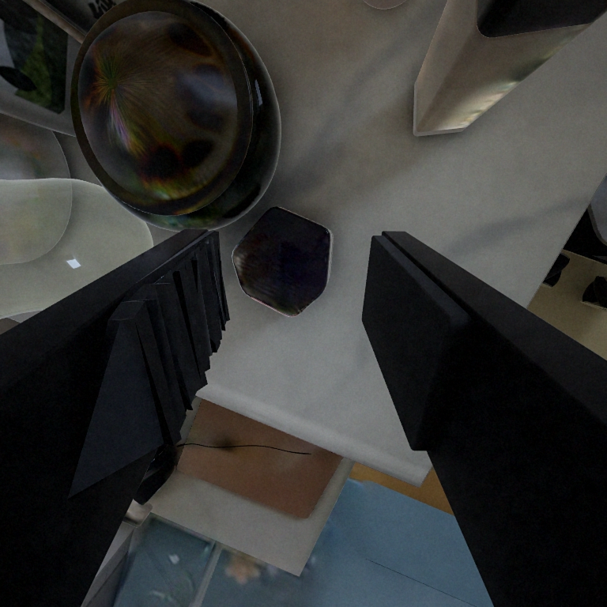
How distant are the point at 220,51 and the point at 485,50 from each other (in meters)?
0.095

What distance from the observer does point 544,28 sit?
7.1cm

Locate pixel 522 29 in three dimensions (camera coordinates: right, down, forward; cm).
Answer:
(5.5, -6.9, 7.1)

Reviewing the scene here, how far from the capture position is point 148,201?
0.130m

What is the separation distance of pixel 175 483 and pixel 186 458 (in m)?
0.058

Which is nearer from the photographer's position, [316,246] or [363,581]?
[316,246]

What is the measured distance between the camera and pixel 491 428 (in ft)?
0.109

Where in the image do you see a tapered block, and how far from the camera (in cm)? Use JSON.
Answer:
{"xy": [450, 88], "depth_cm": 10.1}

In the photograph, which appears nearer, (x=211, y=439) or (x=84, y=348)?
(x=84, y=348)

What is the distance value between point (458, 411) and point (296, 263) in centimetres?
10.8

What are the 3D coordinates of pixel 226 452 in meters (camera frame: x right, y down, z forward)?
(-0.111, 0.214, 0.406)

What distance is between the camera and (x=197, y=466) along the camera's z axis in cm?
41.9

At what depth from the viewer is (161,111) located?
0.102 m

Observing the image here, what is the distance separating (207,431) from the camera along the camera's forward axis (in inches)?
15.85

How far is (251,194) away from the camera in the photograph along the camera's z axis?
13.5 centimetres

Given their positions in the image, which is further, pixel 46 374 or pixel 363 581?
pixel 363 581

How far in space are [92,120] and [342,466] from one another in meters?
0.428

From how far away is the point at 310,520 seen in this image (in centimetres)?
41.6

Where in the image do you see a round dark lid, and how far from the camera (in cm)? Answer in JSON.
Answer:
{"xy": [139, 74], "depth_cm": 9.8}
